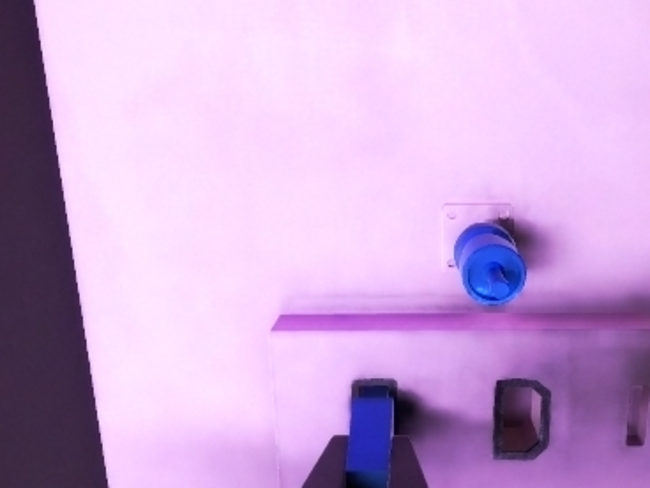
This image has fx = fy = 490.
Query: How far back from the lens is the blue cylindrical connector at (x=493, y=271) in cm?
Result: 9.0 cm
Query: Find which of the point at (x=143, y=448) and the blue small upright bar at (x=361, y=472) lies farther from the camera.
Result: the point at (x=143, y=448)
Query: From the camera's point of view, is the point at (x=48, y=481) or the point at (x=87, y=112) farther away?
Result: the point at (x=48, y=481)
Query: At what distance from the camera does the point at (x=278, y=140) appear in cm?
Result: 11.8 cm
